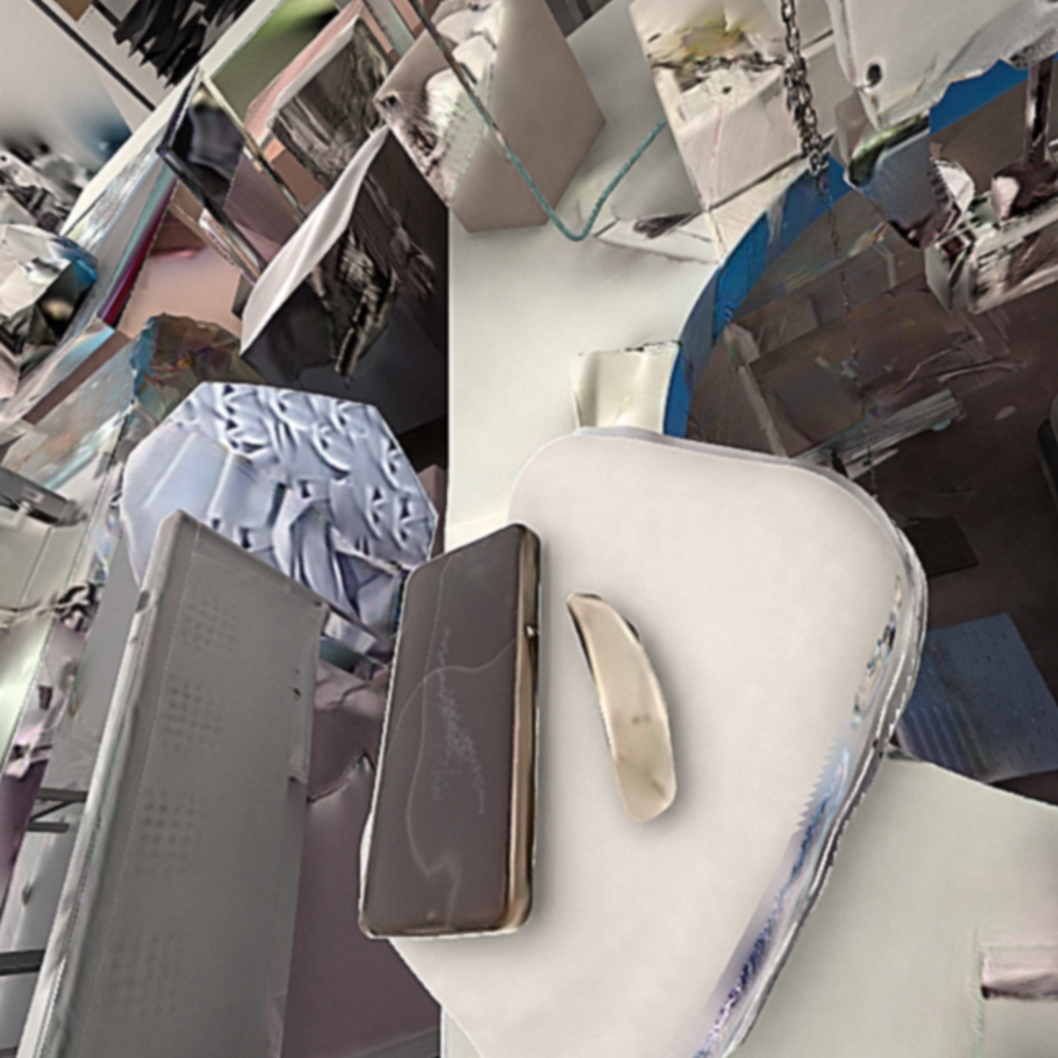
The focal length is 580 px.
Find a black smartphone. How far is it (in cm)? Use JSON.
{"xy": [487, 590], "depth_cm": 25.3}
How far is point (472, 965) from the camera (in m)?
0.210
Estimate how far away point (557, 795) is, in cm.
21.9
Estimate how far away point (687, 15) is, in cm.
42.8
